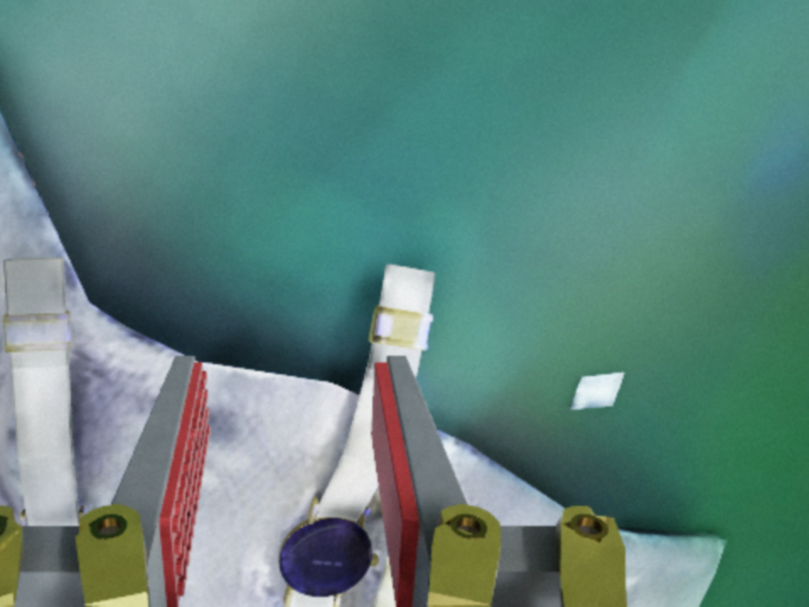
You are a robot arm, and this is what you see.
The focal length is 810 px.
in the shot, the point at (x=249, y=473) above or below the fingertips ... Below
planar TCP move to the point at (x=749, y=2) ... 5.9 inches right; 3.1 inches up
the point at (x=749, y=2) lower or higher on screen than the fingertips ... Higher
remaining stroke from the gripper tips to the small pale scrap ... 4.0 inches
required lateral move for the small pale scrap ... Right
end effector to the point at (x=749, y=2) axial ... 4.6 inches
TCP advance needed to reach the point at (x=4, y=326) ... 2.1 inches
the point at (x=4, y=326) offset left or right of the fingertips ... 3.5 inches left
